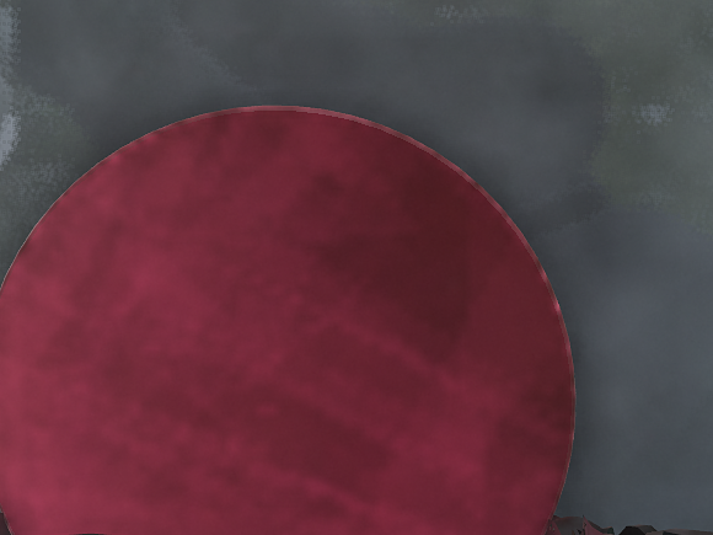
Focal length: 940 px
depth from camera for the surface at (7, 460)
0.140 m
How far are the surface at (7, 460) and the surface at (251, 306) from each other?
0.043 m
Checking: how far is the surface at (6, 376) from the surface at (26, 509)?
0.020 m
Is the surface at (6, 376) at less than 0.09 m from the camera? Write 1 for yes and 0 for no.
0
From this vantage point, how far off is the surface at (359, 170)?
0.137 m
Estimate the camera's range to the surface at (26, 509).
0.141 m
Tell me the distance from the viewpoint to the surface at (251, 306).
0.139 m
Could you estimate how far the surface at (27, 524) is from the camera?
0.141 m
